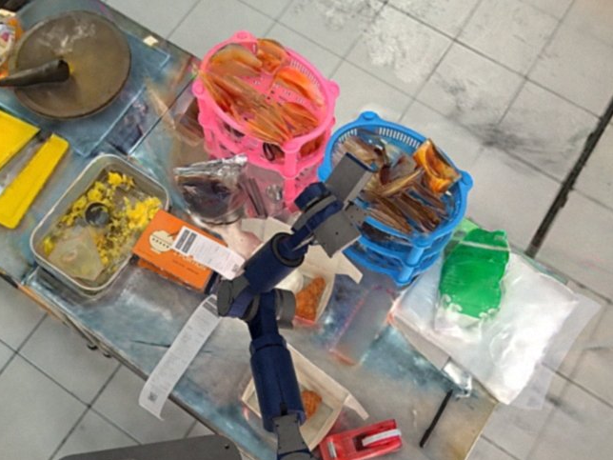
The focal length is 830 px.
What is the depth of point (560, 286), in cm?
180.5
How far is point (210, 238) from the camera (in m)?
1.78
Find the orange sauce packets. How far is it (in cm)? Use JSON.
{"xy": [246, 99], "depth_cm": 165.7}
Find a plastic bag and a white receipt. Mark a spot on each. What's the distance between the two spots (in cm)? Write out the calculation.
Plastic bag: pixel (208, 200), depth ≈ 185.2 cm
White receipt: pixel (192, 330), depth ≈ 182.4 cm
Offset in the image plane ≈ 28.4 cm
Depth offset = 185.2 - 182.4 = 2.8 cm
Total distance = √(offset in the image plane² + depth offset²) = √(28.4² + 2.8²) = 28.5 cm
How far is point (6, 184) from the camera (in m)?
1.95
